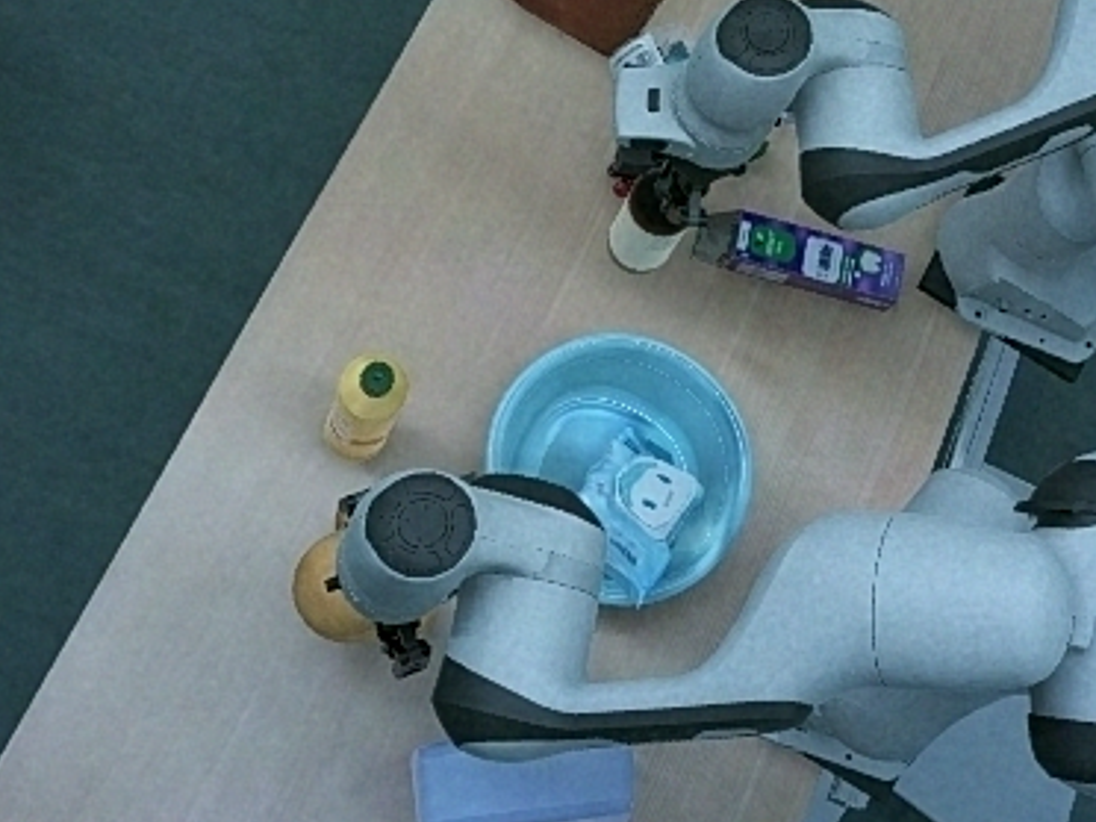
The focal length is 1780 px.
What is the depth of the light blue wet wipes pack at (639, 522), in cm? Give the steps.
Actual size ≈ 10.3 cm
Edges: (586, 483), (672, 547)
Apparent size = √((672 − 586)² + (547 − 483)²) = 107 px
Distance = focal length × actual size ÷ apparent size = 1780 × 10.3 ÷ 107 = 171.3 cm
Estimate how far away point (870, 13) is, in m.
1.40
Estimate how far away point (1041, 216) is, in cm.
178.5
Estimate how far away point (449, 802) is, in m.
1.54
